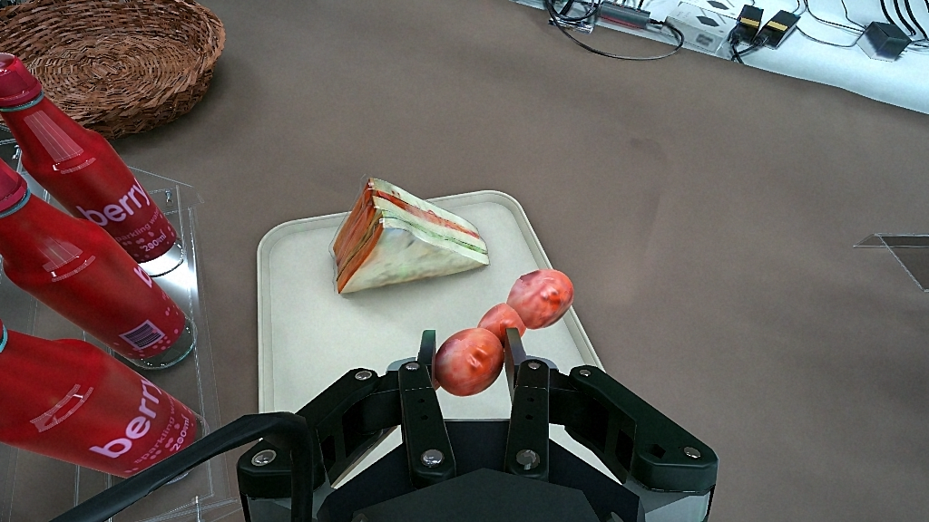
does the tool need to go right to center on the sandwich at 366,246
no
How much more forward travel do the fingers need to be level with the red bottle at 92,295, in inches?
Approx. 1.4 inches.
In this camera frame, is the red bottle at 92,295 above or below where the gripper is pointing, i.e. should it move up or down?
Go up to aim at the red bottle at 92,295.
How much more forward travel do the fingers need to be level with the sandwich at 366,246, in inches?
Approx. 4.5 inches.
